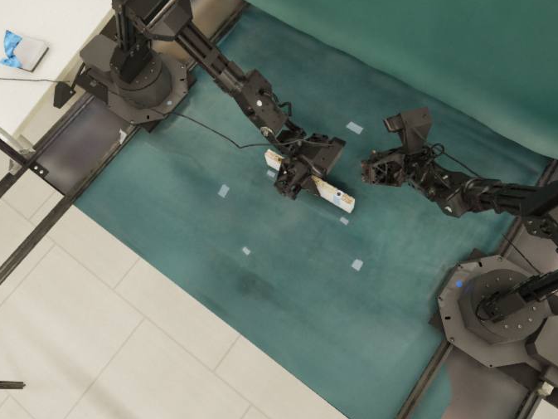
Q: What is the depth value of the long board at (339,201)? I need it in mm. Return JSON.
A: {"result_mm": 1021}
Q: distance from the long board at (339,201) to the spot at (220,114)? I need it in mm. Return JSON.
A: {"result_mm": 380}
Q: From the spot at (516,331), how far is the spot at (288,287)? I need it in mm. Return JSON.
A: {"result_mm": 429}
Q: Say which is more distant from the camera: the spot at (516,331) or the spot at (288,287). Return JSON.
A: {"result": "spot at (288,287)"}
